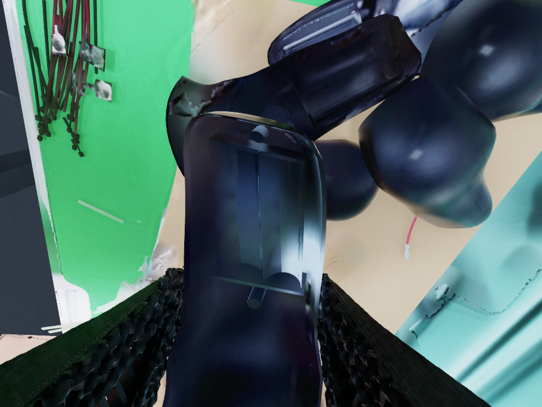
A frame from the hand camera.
Is the surface at (198,170) set back farther from the camera than the wired terminal sets at (50,102)? True or false?
false
Depth reading at the wired black housing at (431,144), in centimeters?
11.9
Tell me the distance from the viewpoint to the surface at (314,103). Answer in centimeters.
14.1
Depth to the surface at (187,192), please. Answer in centimeters.
7.3
Range to the surface at (214,266), in centimeters?
9.1
Verify: the surface at (357,162) has smaller depth from the camera than the surface at (62,256). True or false?
true
Checking: how far is the surface at (220,115) from my camera right now, in centimeters?
6.4
Quick check: how far is the surface at (198,170) from the wired terminal sets at (50,102), in centimeters?
18.8
